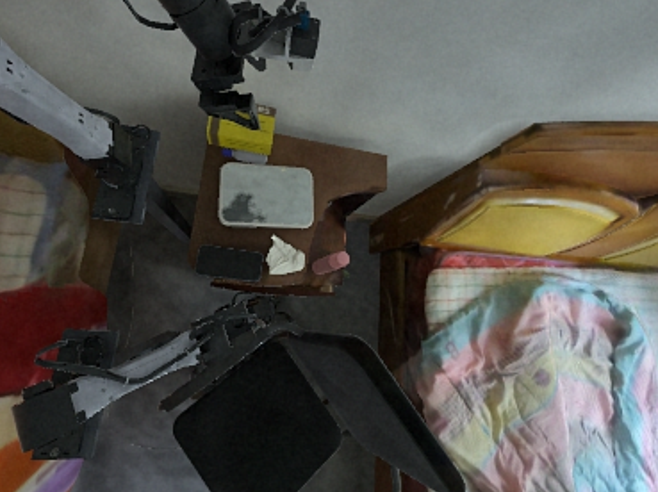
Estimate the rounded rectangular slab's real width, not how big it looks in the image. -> Looks like 6 in.
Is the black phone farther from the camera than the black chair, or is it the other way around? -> I think the black chair.
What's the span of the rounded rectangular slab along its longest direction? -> It's 9 in long.
